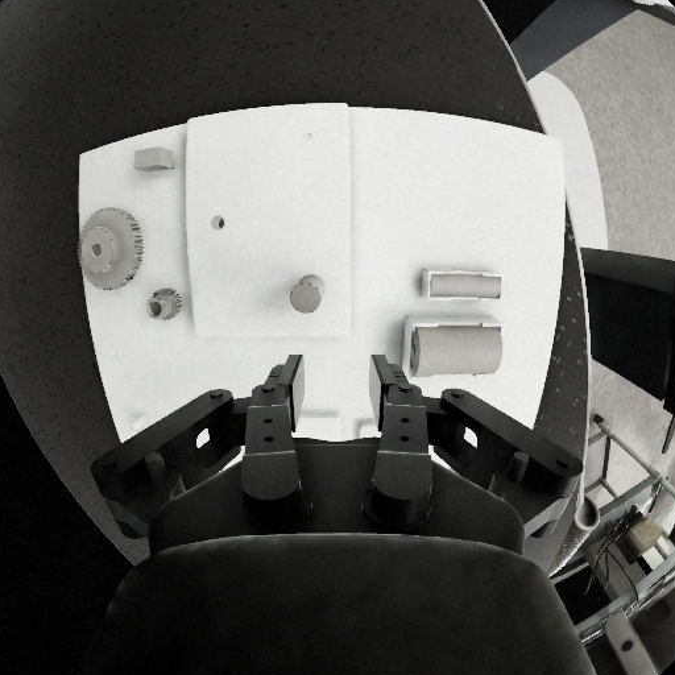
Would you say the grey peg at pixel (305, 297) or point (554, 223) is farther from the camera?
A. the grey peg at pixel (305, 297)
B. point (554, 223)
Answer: B
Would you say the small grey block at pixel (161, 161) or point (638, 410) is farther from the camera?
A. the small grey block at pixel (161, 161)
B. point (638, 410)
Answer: B
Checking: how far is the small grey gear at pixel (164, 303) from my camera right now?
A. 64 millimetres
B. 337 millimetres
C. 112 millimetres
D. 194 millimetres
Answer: D
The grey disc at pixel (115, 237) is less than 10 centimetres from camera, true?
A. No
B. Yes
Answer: A
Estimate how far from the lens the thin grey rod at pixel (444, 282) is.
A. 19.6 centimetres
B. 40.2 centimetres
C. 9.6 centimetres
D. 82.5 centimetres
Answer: A
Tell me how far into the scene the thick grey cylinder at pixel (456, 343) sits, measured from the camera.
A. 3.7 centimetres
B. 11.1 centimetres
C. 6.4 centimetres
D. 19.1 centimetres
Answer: D
